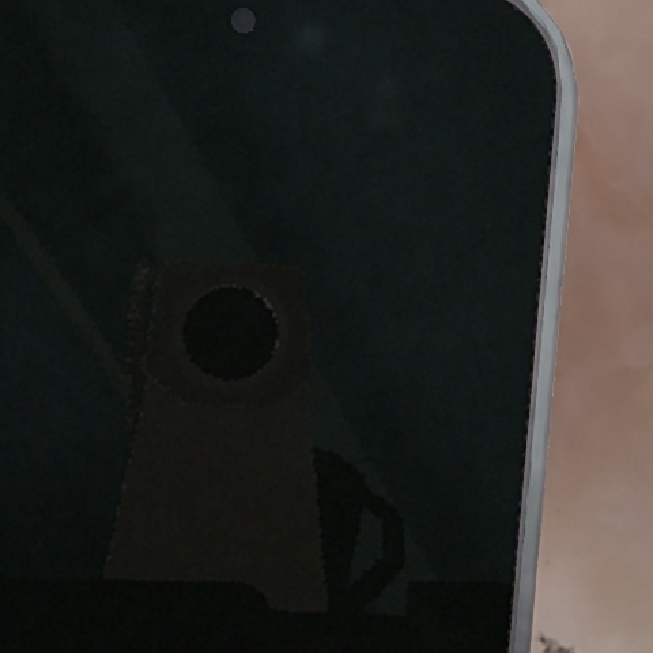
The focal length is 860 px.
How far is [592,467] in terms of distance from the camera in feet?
0.823

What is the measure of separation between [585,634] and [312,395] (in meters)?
0.188

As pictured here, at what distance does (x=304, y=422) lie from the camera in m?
0.094

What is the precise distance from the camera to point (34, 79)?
0.092 meters

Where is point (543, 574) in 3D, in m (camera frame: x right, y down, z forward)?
(0.062, 0.072, 0.246)

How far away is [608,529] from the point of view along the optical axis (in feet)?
0.819

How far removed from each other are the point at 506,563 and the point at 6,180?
0.227 feet

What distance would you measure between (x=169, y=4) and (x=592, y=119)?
194 mm

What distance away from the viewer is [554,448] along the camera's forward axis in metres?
0.250

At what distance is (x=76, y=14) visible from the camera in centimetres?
9.2

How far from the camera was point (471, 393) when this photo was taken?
0.096 m

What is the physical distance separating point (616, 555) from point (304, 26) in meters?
0.202

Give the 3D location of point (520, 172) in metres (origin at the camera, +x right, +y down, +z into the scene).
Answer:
(0.021, -0.017, 0.097)

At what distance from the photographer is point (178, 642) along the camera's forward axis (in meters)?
0.093
